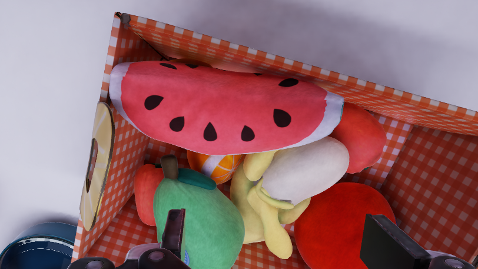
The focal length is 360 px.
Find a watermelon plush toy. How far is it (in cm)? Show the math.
Position in the image: (228, 114)
Edges: (110, 97), (335, 127)
Apparent span = sqrt((335 - 110)^2 + (127 - 97)^2) = 227 px
Real span: about 12.8 cm
Distance from the camera = focal length * real span / apparent span = 360 * 12.8 / 227 = 20.3 cm
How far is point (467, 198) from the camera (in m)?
0.245
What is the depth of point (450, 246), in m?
0.251
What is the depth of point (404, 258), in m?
0.126
